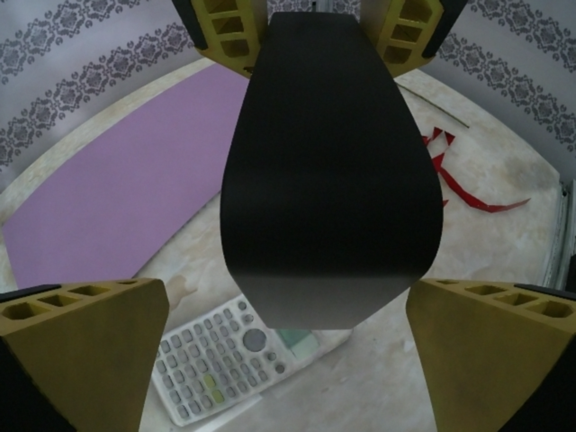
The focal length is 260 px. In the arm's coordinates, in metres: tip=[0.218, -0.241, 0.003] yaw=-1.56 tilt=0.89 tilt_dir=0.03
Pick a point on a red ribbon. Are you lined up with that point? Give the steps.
Red ribbon: at (451, 184)
Going straight down, the gripper lands at: (289, 323)
Error right in the image ≈ 0.198 m
Error up in the image ≈ 0.160 m
Image right, in the arm's axes = (cos(yaw), sin(yaw)) = (cos(-1.56), sin(-1.56)) = (0.011, -1.000)
Image up, in the arm's axes = (-sin(yaw), cos(yaw)) = (1.000, 0.011)
Move = error right * image right + error up * image up = 0.198 * (0.011, -1.000) + 0.160 * (1.000, 0.011) = (0.162, -0.196) m
Goal = tip + move = (0.218, -0.241) + (0.162, -0.196) = (0.380, -0.437) m
Length of the move = sqrt(0.162^2 + (-0.196)^2) = 0.254 m
Lined up (within 0.02 m)? 0.254 >= 0.02, so no
